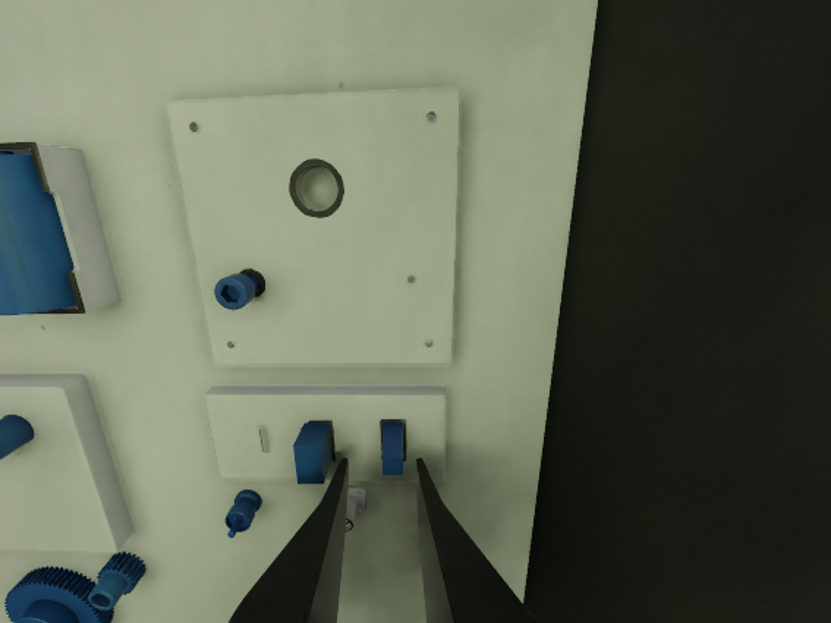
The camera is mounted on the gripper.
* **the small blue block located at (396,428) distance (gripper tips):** 19 mm
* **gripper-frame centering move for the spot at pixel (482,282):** 45 mm right, then 85 mm up
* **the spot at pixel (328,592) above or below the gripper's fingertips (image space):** below
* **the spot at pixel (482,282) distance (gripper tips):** 97 mm
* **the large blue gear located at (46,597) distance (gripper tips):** 240 mm
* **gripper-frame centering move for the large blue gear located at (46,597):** 208 mm left, then 113 mm down
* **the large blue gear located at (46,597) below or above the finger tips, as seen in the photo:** below
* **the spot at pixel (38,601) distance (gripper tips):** 244 mm
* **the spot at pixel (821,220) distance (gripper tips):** 216 mm
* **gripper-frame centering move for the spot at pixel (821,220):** 184 mm right, then 112 mm up
